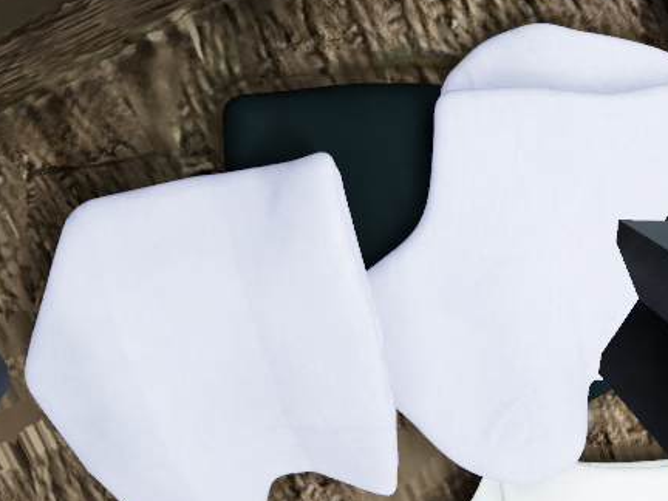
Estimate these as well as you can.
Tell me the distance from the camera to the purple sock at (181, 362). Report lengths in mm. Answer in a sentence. The purple sock at (181, 362) has a depth from the camera of 172 millimeters.
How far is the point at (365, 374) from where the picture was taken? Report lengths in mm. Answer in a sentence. Seen from the camera, the point at (365, 374) lies at a depth of 164 millimeters.
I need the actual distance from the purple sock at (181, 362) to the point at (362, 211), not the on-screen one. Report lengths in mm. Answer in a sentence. The distance from the purple sock at (181, 362) to the point at (362, 211) is 54 millimeters.
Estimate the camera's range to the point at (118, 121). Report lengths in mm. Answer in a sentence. The range from the camera to the point at (118, 121) is 193 millimeters.
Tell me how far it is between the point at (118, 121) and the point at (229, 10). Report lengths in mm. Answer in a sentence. Going straight from the point at (118, 121) to the point at (229, 10) covers 41 millimeters.
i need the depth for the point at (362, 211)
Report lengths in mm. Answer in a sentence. Measured from the camera, the point at (362, 211) is 180 millimeters away.
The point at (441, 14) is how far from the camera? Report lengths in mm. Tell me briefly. The point at (441, 14) sits 193 millimeters from the camera.
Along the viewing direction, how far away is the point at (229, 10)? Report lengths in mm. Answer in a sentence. In this image, the depth of the point at (229, 10) is roughly 191 millimeters.
